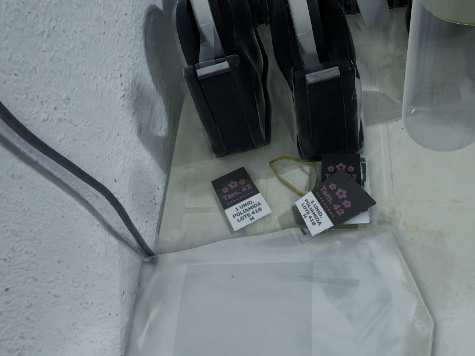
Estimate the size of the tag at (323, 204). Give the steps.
Physical size ~ 6.2 cm
Edges: (301, 216), (359, 185)
Size in the image = sqrt((359 - 301)**2 + (216 - 185)**2) = 66 px
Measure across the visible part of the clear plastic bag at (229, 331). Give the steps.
Physical size ~ 11.9 cm
Edges: (176, 330), (311, 333)
Size in the image = sqrt((311 - 176)**2 + (333 - 330)**2) = 135 px
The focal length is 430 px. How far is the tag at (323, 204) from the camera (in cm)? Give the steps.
Depth = focal length * physical size / size in the image = 430 * 6.2 / 66 = 40.4 cm
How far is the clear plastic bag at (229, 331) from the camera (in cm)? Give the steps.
Depth = focal length * physical size / size in the image = 430 * 11.9 / 135 = 37.9 cm
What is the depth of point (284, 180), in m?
0.438
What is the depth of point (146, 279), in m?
0.402
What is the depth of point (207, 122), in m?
0.419
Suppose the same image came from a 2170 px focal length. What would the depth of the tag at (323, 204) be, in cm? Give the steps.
Depth = focal length * physical size / size in the image = 2170 * 6.2 / 66 = 203.8 cm
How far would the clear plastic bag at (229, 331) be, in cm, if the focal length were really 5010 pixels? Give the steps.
Depth = focal length * physical size / size in the image = 5010 * 11.9 / 135 = 441.6 cm
